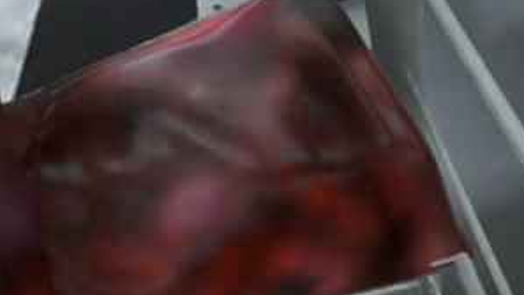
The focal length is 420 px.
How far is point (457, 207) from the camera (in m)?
0.855
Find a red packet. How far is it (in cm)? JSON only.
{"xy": [140, 204], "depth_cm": 16.0}
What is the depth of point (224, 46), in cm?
15.7
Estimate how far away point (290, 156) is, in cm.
15.7
